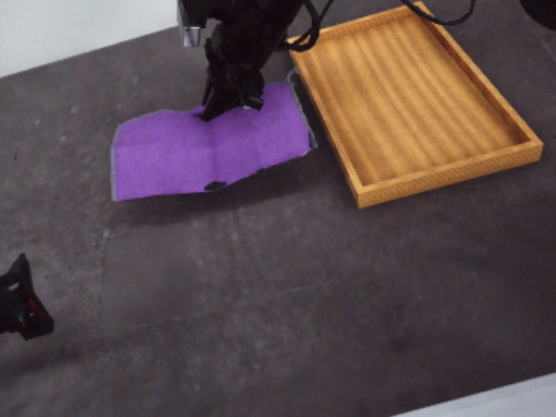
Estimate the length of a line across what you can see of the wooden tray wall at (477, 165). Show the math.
True size ≈ 19.2 cm
Edge pixels: (365, 196), (542, 148)
Size in pixels = √((542 − 365)² + (196 − 148)²) = 183 px
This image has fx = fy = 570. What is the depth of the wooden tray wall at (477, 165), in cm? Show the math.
Distance from the camera = focal length × true size / size in pixels = 570 × 19.2 / 183 = 59.8 cm
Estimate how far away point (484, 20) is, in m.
0.80
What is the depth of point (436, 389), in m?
0.48
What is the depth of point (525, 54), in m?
0.73
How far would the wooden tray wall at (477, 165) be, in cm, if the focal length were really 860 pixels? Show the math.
Distance from the camera = focal length × true size / size in pixels = 860 × 19.2 / 183 = 90.2 cm
